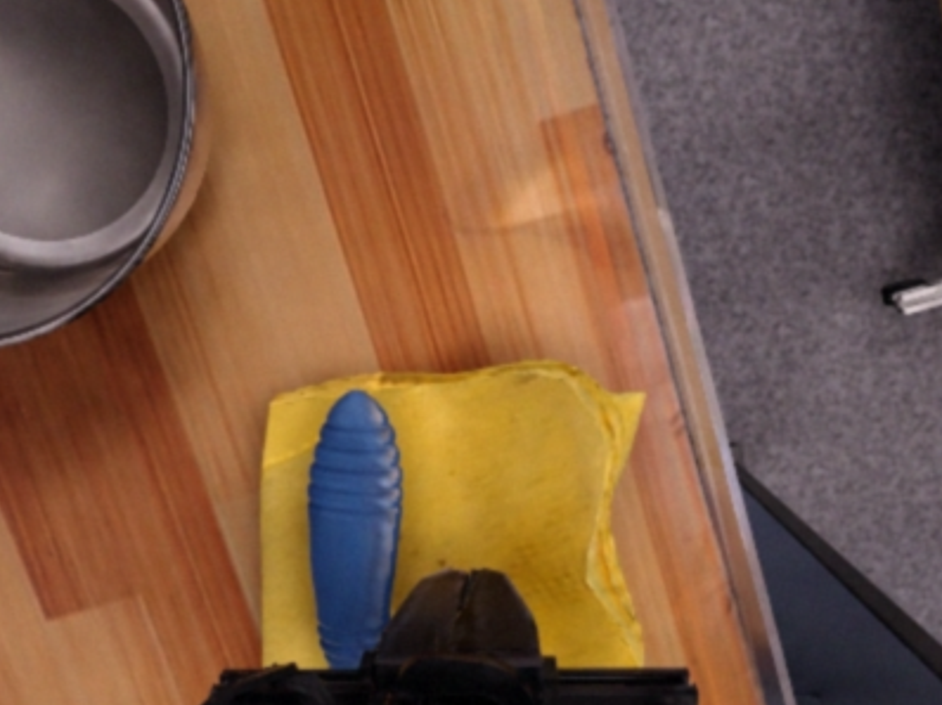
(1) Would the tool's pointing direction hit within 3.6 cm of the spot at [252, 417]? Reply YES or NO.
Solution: NO
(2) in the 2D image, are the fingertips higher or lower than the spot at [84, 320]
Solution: lower
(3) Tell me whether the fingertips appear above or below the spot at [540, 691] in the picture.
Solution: above
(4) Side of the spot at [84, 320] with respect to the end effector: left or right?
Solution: left
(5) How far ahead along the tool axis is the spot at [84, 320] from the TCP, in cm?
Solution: 2.5 cm
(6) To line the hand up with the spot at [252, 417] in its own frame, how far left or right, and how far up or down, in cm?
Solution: 6.3 cm left / 4.6 cm up
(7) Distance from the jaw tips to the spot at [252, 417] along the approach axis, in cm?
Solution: 2.5 cm
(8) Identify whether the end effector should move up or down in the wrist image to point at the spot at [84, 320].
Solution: up
